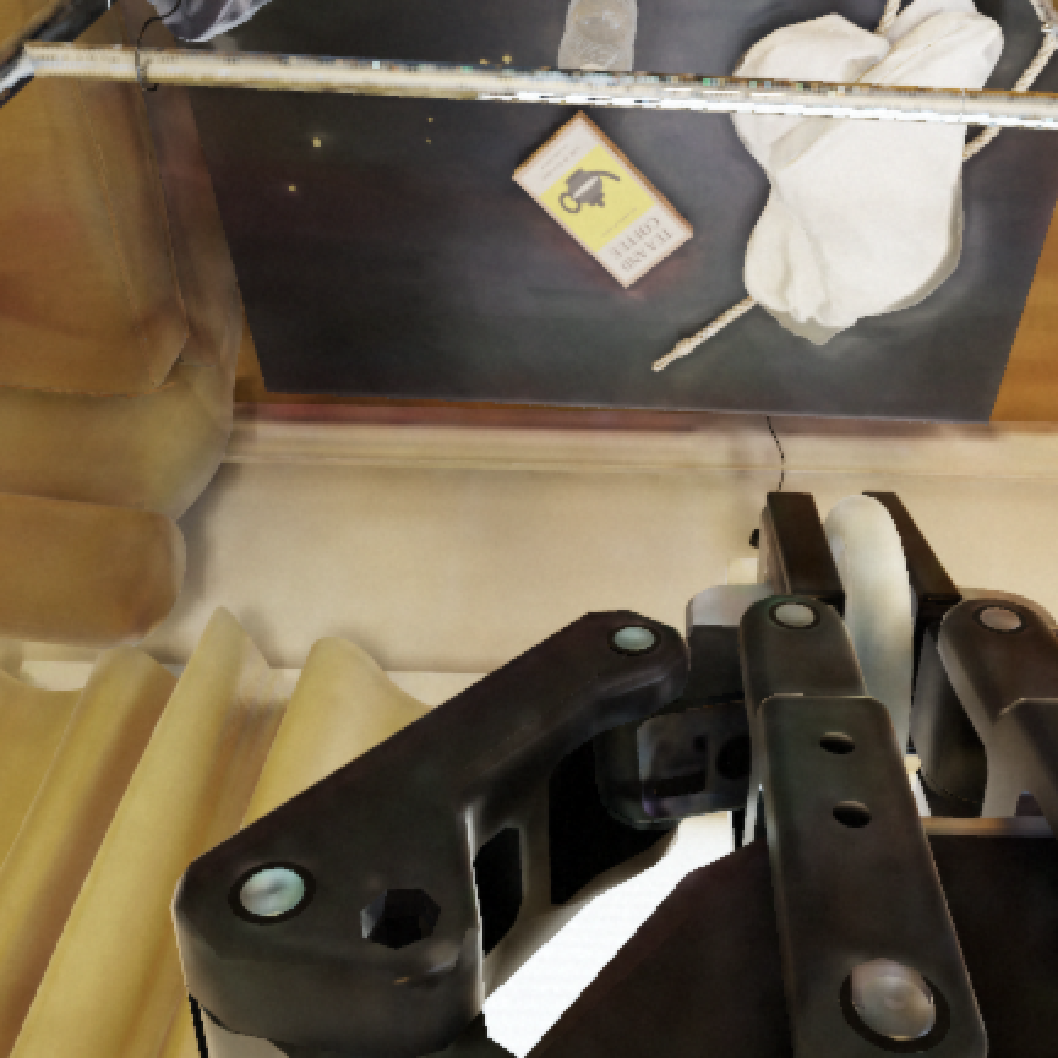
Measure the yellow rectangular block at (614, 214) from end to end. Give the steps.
Actual size ≈ 17.7 cm
Edge pixels: (545, 142), (659, 261)
Size in the image = √((659 − 545)² + (261 − 142)²) = 165 px
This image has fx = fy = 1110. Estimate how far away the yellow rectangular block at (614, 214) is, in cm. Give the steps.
Distance = focal length × actual size ÷ size in the image = 1110 × 17.7 ÷ 165 = 119.1 cm
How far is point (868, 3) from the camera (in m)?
1.04
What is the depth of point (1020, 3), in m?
1.03
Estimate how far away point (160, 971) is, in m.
1.09
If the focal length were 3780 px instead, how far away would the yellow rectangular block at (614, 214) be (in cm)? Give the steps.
Distance = focal length × actual size ÷ size in the image = 3780 × 17.7 ÷ 165 = 405.5 cm
